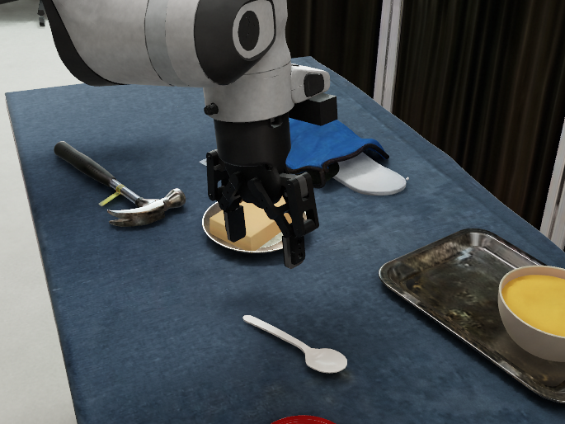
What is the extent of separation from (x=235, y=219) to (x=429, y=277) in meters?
0.245

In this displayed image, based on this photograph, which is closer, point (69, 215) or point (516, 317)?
point (516, 317)

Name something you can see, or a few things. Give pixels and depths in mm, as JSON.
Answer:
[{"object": "hammer", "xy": [152, 214], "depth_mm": 947}, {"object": "bowl", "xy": [539, 302], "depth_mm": 766}, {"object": "white spoon", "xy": [317, 360], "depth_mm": 747}, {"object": "white rounded slab", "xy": [357, 173], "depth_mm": 1064}]

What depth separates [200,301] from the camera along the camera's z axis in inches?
32.42

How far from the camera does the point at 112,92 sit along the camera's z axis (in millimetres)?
1316

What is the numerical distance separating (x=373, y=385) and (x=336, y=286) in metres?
0.156

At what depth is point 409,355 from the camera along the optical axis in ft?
2.484

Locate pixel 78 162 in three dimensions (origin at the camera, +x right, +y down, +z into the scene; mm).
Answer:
(-295, -73, 1051)

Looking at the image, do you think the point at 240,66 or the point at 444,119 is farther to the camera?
the point at 444,119

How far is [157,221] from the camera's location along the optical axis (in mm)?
959

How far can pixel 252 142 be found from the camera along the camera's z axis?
0.691m

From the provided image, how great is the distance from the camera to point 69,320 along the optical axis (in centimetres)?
79.3

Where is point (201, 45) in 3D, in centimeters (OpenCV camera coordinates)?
(-6.2, -12.9, 55.3)

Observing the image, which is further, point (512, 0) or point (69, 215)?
point (512, 0)

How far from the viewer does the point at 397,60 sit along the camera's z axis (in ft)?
4.788

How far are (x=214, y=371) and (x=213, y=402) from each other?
0.041m

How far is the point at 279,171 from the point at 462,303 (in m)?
0.276

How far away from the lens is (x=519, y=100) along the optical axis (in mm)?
1119
